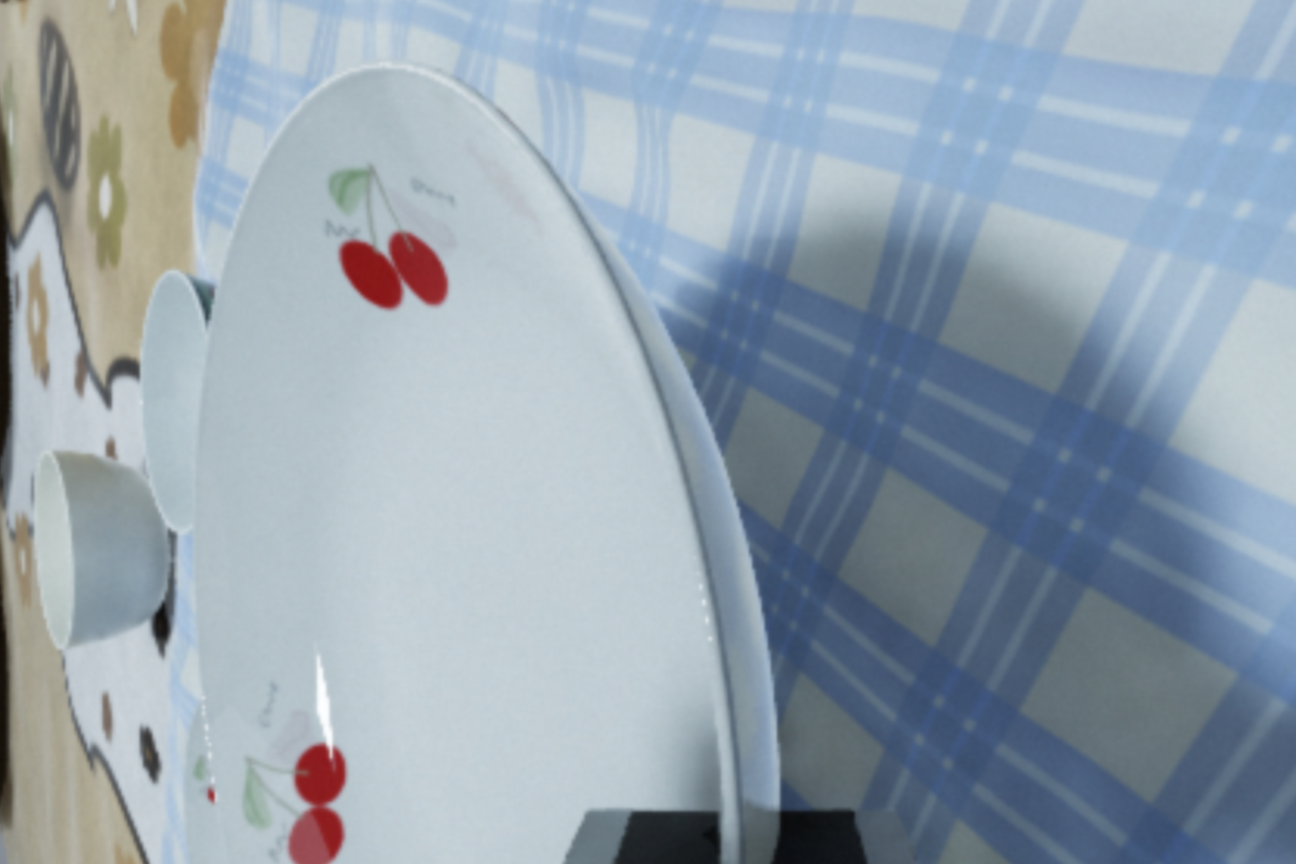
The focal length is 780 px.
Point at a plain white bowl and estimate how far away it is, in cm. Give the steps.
Pixel: (88, 501)
Endpoints: (93, 453), (110, 639)
Span in pixels = √((110 - 93)² + (639 - 453)²) = 187 px
True span ≈ 12.7 cm
Depth = focal length × true span / span in pixels = 780 × 12.7 / 187 = 53.0 cm
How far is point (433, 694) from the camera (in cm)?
16.7
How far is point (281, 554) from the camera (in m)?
0.194
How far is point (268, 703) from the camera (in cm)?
19.6
